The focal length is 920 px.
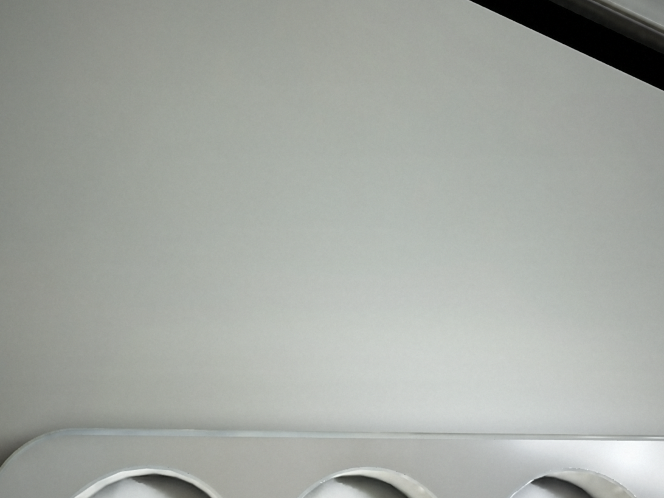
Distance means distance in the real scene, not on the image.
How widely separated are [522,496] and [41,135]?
142 mm

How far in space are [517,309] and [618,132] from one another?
0.206ft

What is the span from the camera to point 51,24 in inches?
9.27

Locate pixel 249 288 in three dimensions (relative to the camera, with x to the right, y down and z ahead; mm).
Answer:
(-20, 10, 226)

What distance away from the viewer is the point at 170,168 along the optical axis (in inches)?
9.08

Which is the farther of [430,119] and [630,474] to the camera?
[430,119]

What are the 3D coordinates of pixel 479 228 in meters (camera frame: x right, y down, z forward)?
(0.039, -0.005, 0.242)

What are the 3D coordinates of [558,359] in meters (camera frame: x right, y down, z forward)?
(0.059, 0.028, 0.236)

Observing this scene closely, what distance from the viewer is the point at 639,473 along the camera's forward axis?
0.609 feet

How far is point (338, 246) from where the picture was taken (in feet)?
0.765

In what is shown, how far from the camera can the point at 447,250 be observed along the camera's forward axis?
23.9cm

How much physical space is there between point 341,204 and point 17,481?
106 mm

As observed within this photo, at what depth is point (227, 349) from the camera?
22.1 centimetres

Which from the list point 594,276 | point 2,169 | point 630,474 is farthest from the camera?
point 594,276

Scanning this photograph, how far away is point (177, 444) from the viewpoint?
174mm

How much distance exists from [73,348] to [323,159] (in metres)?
0.078

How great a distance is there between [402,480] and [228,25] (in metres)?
0.129

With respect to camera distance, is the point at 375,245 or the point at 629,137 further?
the point at 629,137

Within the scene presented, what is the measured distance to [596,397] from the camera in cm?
23.5

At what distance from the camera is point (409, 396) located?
226 millimetres

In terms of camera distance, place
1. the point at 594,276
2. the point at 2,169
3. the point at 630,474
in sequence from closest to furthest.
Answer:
the point at 630,474
the point at 2,169
the point at 594,276
